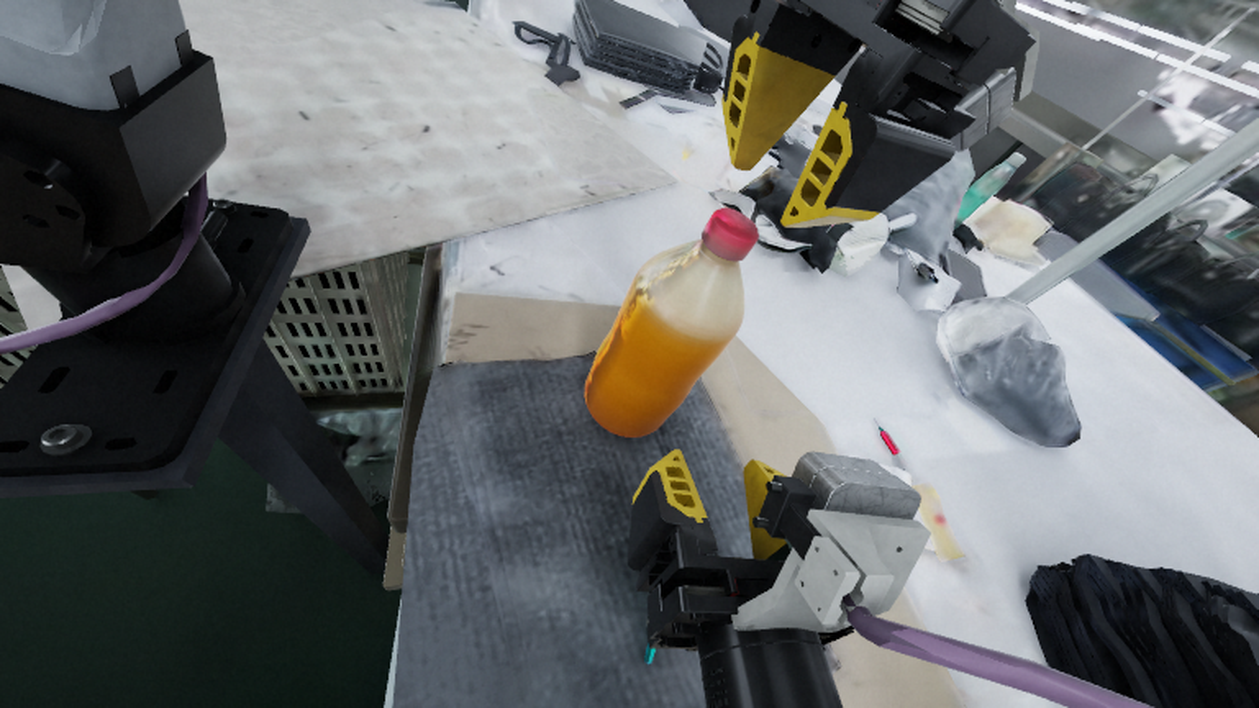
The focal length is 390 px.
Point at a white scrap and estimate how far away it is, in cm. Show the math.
Position in the image: (931, 285)
Endpoints: (910, 306), (934, 265)
Size in pixels = √((934 − 910)² + (306 − 265)²) = 48 px
Physical size ≈ 9.1 cm
Distance from the camera = focal length × physical size / size in pixels = 390 × 9.1 / 48 = 73.9 cm
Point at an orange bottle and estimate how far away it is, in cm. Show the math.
Position in the image: (622, 390)
Endpoints: (618, 313), (709, 367)
Size in pixels = √((709 − 618)² + (367 − 313)²) = 106 px
Physical size ≈ 7.9 cm
Distance from the camera = focal length × physical size / size in pixels = 390 × 7.9 / 106 = 29.1 cm
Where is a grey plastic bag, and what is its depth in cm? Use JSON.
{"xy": [1017, 371], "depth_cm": 55.8}
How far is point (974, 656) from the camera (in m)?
0.097
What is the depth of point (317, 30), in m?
0.652
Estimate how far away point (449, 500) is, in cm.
29.2
